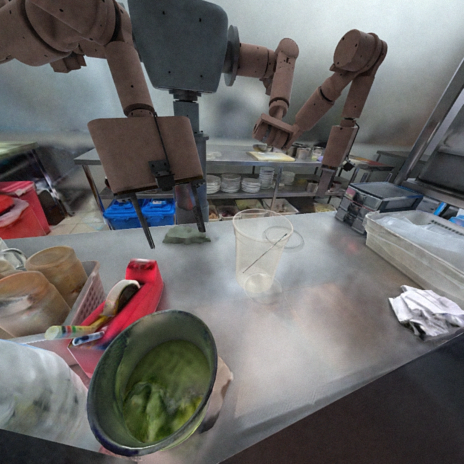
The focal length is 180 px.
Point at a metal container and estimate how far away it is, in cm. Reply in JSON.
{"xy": [167, 399], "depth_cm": 27.5}
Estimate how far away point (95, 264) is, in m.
0.375
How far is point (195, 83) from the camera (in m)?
0.627
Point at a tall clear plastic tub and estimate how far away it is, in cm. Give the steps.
Position in the image: (261, 231)
Opposite edges: (238, 284), (269, 210)
Size in the image = sqrt((269 - 238)^2 + (284 - 210)^2) = 80 px
Real size: about 21.1 cm
Depth = focal length * real size / size in the image = 180 * 21.1 / 80 = 47.5 cm
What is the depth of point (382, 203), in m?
0.661
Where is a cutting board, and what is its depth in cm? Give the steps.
Position in the image: (281, 155)
Opposite edges: (248, 156), (292, 157)
Size in the image = sqrt((292 - 248)^2 + (157 - 156)^2) = 44 px
Real size: about 45.1 cm
Depth = focal length * real size / size in the image = 180 * 45.1 / 44 = 184.5 cm
